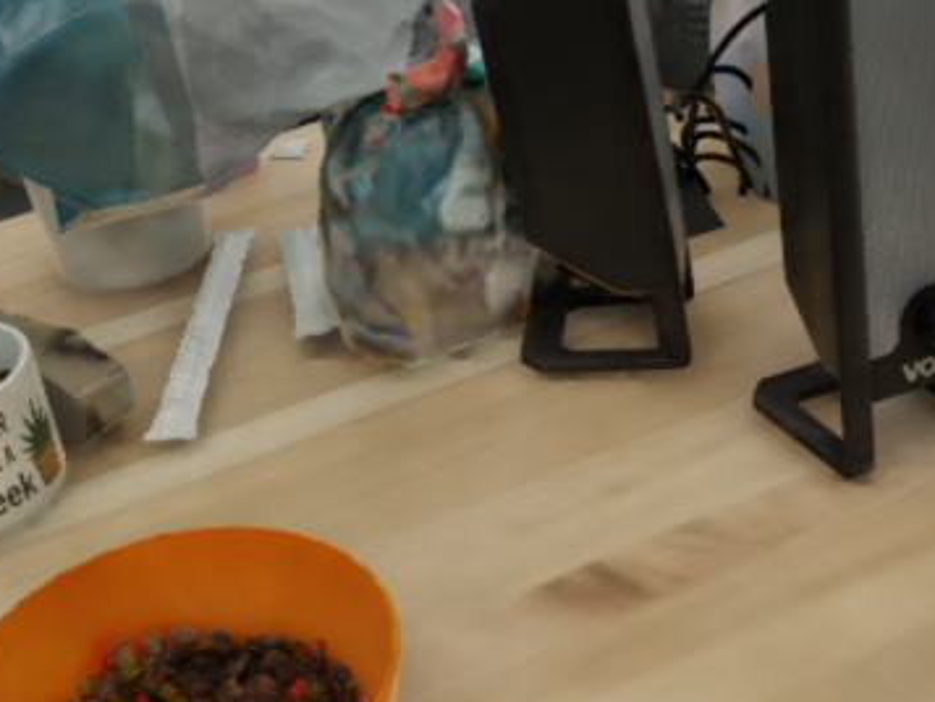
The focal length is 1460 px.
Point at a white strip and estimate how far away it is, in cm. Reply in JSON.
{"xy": [221, 263], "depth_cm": 68.1}
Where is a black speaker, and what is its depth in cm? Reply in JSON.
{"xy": [574, 171], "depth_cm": 52.8}
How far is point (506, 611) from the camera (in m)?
0.45
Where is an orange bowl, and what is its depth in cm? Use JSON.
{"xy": [210, 561], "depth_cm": 43.5}
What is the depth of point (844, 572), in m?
0.44
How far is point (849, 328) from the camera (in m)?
0.45
